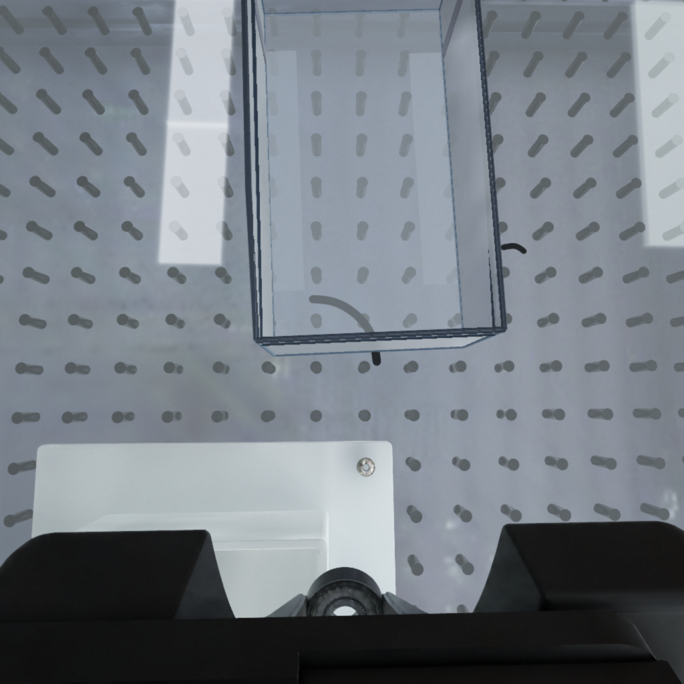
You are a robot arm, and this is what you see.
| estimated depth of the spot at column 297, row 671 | 3.7 centimetres |
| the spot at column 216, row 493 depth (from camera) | 24.0 centimetres |
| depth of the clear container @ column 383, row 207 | 26.2 centimetres |
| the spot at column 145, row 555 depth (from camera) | 4.8 centimetres |
